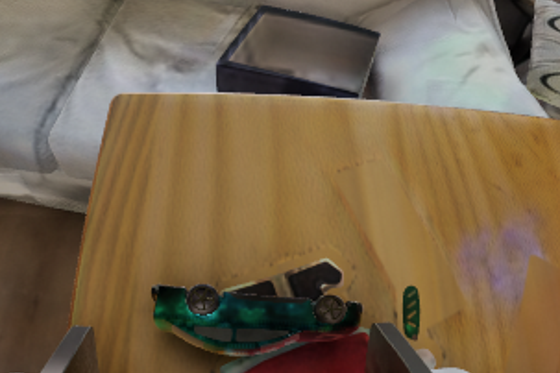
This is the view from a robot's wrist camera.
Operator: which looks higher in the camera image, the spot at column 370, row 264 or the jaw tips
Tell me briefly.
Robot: In the camera image, the spot at column 370, row 264 appears higher than the jaw tips.
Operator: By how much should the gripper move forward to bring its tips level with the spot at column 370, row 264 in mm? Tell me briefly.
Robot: 30 millimeters.
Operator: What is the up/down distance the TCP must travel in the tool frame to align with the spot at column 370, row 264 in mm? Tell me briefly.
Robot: I'd say 14 millimeters up.
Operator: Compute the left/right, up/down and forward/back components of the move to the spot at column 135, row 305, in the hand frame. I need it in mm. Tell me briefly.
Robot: Move the gripper 36 millimeters to the left, 2 millimeters up and 20 millimeters forward.
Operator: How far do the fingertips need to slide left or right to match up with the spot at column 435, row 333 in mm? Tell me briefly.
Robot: 80 millimeters to the right.
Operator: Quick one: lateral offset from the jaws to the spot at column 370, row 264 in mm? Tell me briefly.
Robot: Looks like 56 millimeters to the right.
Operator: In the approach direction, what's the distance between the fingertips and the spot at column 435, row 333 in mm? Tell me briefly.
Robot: 10 millimeters.
